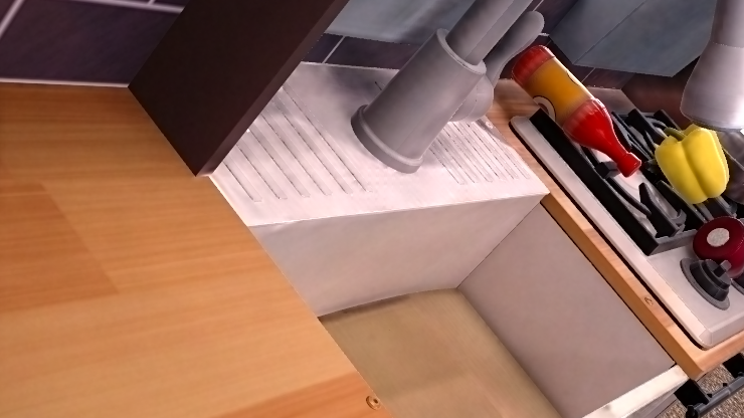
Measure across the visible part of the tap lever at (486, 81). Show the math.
Physical size ≈ 7.8 cm
Opposite edges: (460, 122), (534, 11)
Apparent size = sqrt((534 - 460)^2 + (122 - 11)^2) = 133 px
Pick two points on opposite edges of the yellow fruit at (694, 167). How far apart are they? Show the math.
Physical size ≈ 5.7 cm
Opposite edges: (680, 130), (706, 198)
Apparent size = sqrt((706 - 680)^2 + (198 - 130)^2) = 73 px
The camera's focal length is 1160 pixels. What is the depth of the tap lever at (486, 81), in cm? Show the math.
Depth = focal length * physical size / apparent size = 1160 * 7.8 / 133 = 68.0 cm
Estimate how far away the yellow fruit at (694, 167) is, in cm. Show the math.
Depth = focal length * physical size / apparent size = 1160 * 5.7 / 73 = 90.6 cm
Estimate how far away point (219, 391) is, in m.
0.432
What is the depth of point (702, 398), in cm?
86.9
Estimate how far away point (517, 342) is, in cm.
83.2
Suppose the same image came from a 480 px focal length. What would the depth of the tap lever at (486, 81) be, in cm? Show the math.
Depth = focal length * physical size / apparent size = 480 * 7.8 / 133 = 28.2 cm
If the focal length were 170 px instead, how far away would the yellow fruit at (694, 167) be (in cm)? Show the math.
Depth = focal length * physical size / apparent size = 170 * 5.7 / 73 = 13.3 cm
